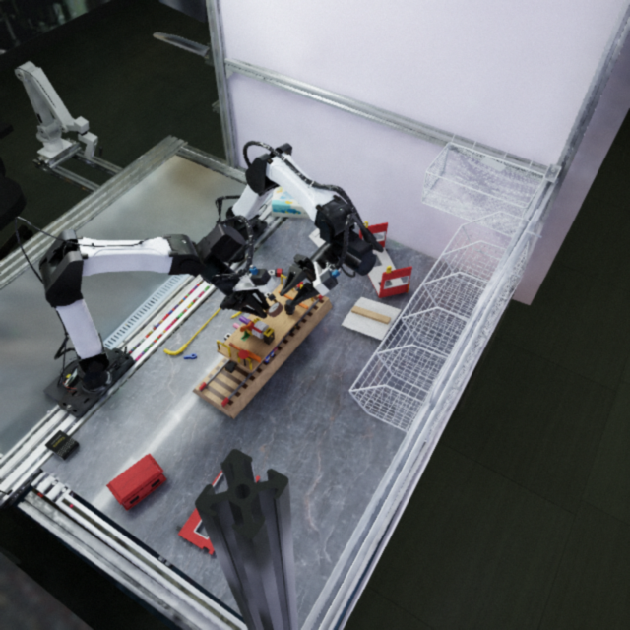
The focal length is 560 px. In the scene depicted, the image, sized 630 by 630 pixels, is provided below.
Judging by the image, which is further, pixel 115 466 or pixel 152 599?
pixel 115 466

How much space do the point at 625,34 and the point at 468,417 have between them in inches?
58.79

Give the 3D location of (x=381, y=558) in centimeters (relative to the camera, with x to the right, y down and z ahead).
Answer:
(22.5, 82.4, 188.6)

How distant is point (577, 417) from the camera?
2231 mm

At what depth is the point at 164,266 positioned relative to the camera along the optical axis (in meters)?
1.172

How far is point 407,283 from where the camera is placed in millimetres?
1587

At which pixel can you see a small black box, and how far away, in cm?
[57, 443], 129.5 cm

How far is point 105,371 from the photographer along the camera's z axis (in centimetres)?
138.2

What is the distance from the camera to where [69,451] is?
4.217 ft

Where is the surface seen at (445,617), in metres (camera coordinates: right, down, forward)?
(0.416, 0.965, 1.779)

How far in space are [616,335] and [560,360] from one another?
0.323 m

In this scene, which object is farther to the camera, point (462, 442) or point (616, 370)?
point (616, 370)

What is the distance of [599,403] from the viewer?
2275mm

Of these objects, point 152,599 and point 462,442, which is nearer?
point 152,599

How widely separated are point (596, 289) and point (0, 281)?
8.142 ft

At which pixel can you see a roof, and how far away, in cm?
(377, 320), 151.9 cm

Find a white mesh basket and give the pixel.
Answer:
[501,167]

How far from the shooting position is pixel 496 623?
1.771 m

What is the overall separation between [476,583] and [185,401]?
3.874ft

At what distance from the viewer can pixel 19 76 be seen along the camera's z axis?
1.711m
